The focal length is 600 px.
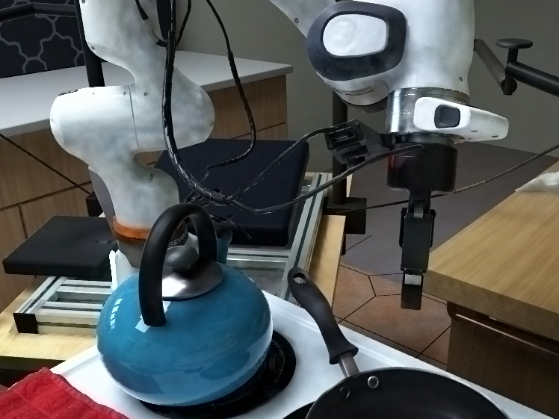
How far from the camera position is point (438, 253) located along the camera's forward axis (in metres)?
0.972

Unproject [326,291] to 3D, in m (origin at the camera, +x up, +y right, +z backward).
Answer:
(-0.166, 0.096, -1.206)

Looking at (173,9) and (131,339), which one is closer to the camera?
(131,339)

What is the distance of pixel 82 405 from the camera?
0.661 metres

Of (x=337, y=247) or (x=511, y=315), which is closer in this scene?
(x=511, y=315)

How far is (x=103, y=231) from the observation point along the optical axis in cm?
131.0

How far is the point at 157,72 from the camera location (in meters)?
0.937

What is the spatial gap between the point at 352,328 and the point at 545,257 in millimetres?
1474

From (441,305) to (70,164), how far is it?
5.062 ft

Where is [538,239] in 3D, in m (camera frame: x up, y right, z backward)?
(-0.051, 0.444, -1.005)

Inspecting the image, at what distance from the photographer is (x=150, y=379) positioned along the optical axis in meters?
0.614

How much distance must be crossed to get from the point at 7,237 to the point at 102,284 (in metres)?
0.708

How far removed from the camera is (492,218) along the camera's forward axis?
1.091m

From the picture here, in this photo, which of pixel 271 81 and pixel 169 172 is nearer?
pixel 169 172

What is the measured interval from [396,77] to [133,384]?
1.375 feet

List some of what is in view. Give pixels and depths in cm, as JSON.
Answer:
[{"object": "blue kettle", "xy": [145, 359], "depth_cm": 61.2}]

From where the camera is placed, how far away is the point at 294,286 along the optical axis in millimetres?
718

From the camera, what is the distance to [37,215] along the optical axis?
179.3cm
